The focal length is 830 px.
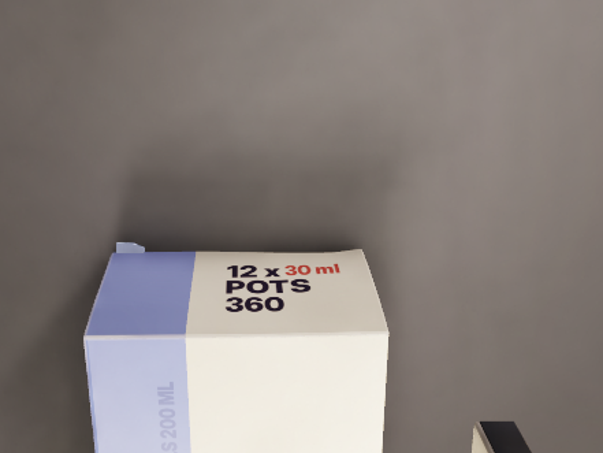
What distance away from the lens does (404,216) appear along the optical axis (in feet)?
0.769

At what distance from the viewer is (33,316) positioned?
23.9cm

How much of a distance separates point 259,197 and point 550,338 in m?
0.099

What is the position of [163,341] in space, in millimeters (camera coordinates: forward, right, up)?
(195, -33, -27)

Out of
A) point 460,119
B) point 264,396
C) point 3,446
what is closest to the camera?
point 264,396

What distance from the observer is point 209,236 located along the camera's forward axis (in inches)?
9.15

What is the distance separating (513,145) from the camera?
0.228 m

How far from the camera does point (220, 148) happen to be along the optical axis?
0.222m

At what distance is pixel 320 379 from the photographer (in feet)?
0.662

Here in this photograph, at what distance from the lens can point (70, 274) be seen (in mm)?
234

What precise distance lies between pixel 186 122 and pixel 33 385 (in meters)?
0.096

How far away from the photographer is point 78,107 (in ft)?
0.704

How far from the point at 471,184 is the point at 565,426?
0.296ft

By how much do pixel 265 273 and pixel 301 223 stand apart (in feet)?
0.064

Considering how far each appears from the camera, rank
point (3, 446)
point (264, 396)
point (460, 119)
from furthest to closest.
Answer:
point (3, 446)
point (460, 119)
point (264, 396)

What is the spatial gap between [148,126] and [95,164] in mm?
18

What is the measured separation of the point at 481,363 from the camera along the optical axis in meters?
0.256

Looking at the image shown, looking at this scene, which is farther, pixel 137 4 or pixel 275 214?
pixel 275 214

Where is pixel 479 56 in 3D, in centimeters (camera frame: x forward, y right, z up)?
(21.8, 4.6, 4.4)

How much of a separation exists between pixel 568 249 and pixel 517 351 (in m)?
0.035

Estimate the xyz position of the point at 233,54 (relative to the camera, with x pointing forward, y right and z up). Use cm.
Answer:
(21.2, -1.8, 4.4)

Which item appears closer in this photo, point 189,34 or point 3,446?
point 189,34

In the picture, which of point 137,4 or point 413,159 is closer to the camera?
point 137,4
